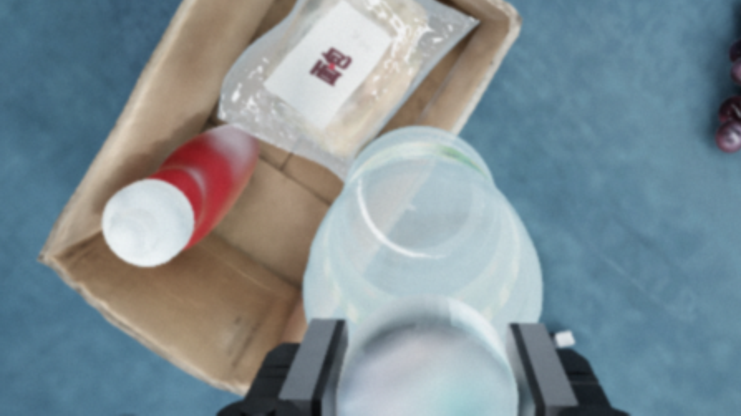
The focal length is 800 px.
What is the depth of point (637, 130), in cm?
53.9
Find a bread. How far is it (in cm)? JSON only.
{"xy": [358, 77], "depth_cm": 48.2}
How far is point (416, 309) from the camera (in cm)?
14.2
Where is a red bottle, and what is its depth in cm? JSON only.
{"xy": [221, 161], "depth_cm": 44.7}
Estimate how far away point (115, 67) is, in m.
0.533
